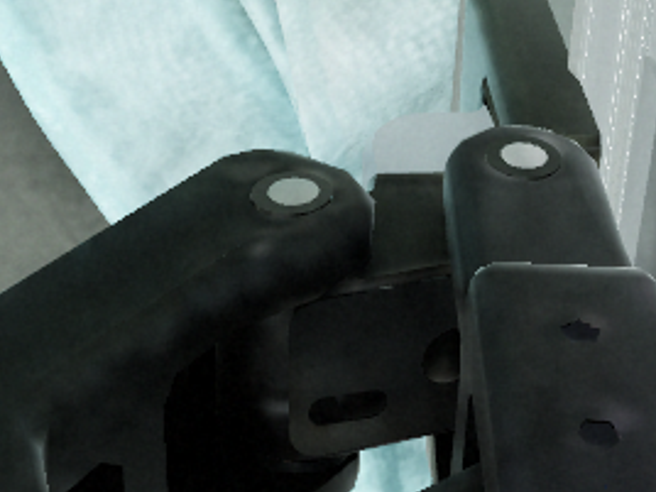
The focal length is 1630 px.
Estimate depth: pixel (228,356). (Unit: m) Round it. -> 0.12
Tell me how far into the scene pixel (72,25) sits, measured from the camera. (Unit: m) Round it. -> 0.21
camera to pixel (468,449) longer than camera to pixel (236,419)? (Y/N) -> N.
How far is pixel (170,480) away from pixel (228,356) in m? Round it. -> 0.01
Depth estimate for pixel (223,294), please. (Unit: m) Round it. -> 0.11
How much distance separates the camera from pixel (170,480) in m? Round it. -> 0.13
Measure the straight-line distance from pixel (72,25) to pixel (223,294). (Unit: m) Round it. -> 0.11
Find the depth of pixel (238,339). (Unit: m) Round it. -> 0.12
